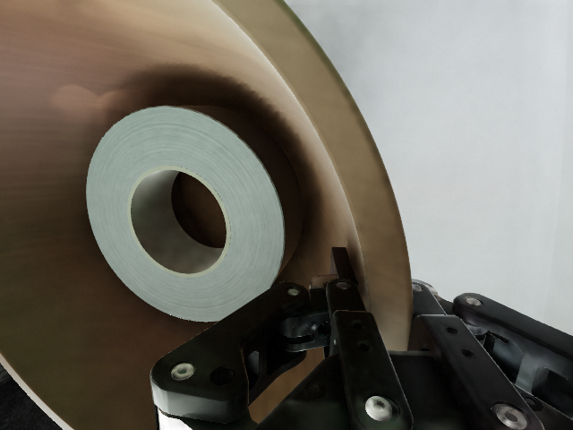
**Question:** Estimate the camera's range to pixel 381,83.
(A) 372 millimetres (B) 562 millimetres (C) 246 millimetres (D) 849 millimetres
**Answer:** C

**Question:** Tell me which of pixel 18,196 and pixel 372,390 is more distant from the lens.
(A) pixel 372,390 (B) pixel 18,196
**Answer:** B

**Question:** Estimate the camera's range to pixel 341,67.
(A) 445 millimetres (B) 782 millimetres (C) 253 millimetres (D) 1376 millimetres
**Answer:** C

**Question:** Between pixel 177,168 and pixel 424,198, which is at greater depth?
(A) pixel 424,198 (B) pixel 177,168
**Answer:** A

